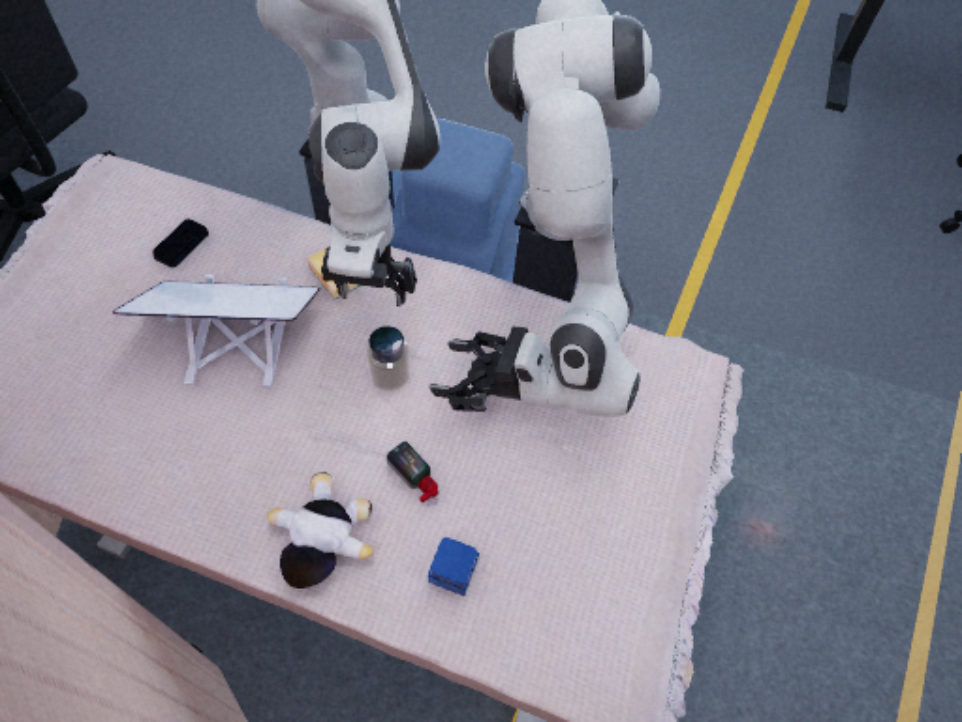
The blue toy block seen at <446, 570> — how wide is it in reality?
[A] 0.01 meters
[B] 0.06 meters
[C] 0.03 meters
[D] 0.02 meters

[B] 0.06 meters

